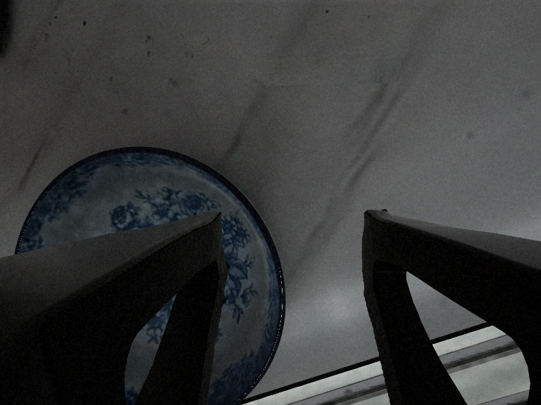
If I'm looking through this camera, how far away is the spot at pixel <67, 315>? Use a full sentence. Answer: The camera sees the spot at pixel <67, 315> at a depth of 2.7cm.
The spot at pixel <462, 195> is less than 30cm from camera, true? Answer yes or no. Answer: Yes.
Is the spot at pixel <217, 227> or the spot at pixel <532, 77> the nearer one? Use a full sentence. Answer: Of the spot at pixel <217, 227> and the spot at pixel <532, 77>, nearest the camera position is the spot at pixel <217, 227>.
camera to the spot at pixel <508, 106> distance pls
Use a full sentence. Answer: Along the camera's viewing axis, the spot at pixel <508, 106> is 18.2cm out.
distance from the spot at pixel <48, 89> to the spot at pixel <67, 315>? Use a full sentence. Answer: The distance separating the spot at pixel <48, 89> and the spot at pixel <67, 315> is roughly 22.9cm.
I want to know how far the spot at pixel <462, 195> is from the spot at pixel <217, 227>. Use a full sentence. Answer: A string stretched from the spot at pixel <462, 195> to the spot at pixel <217, 227> would measure 14.6cm.
